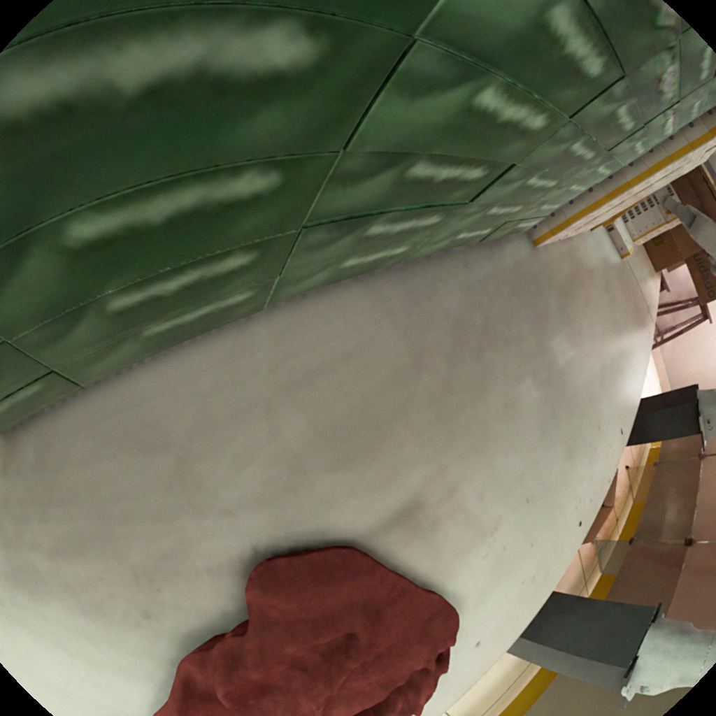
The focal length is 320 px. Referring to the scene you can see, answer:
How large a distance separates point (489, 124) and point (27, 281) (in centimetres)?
10.9

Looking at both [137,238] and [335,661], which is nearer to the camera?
[137,238]

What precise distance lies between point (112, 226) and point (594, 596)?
201.4cm

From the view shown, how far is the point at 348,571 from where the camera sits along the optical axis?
10.6 centimetres

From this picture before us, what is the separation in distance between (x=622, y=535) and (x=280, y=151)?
7.403 ft

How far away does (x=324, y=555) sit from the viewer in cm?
10.7

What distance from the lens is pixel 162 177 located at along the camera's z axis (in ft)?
0.13

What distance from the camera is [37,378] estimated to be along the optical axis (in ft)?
0.21

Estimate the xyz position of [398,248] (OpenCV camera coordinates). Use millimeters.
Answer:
(19, -51, 145)

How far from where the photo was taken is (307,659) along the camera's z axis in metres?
0.08

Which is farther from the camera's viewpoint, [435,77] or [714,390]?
[714,390]

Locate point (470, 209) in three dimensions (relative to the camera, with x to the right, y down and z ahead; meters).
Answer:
(0.052, -0.068, 0.132)

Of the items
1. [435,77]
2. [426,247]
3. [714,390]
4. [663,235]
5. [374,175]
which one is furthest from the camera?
[714,390]

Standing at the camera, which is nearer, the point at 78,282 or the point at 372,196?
the point at 78,282

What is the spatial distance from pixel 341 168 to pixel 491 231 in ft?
0.55

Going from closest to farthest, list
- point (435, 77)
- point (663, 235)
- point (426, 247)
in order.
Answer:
point (435, 77), point (426, 247), point (663, 235)

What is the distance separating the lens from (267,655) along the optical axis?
7.5cm

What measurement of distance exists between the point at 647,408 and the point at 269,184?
143.1cm

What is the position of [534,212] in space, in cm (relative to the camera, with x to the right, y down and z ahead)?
(13.0, -10.7, 19.8)

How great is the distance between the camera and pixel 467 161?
8.5 centimetres

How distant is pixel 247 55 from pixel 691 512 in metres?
1.87

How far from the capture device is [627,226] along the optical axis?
22.45 inches

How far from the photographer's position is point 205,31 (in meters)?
0.02
